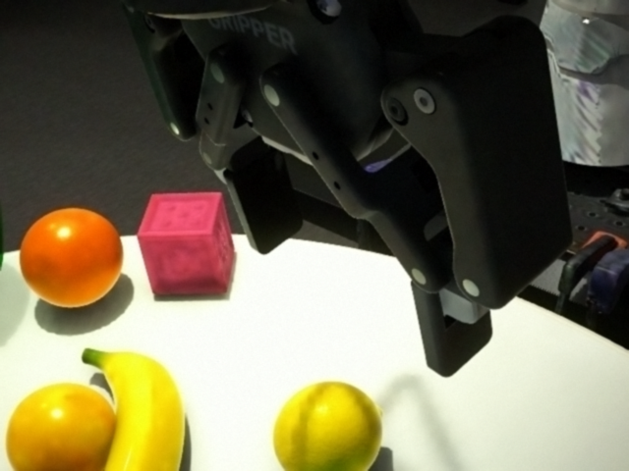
The image puts the pink block near (197, 232) at a depth of 52.2 cm.
The distance separating the pink block near (197, 232) and the orange fruit near (50, 263) is roughly 10.1 cm.
The actual distance between the yellow banana near (146, 385) and the point at (415, 111) is close to 33.1 cm.
The scene depth at the yellow banana near (146, 385) is 43.3 cm.
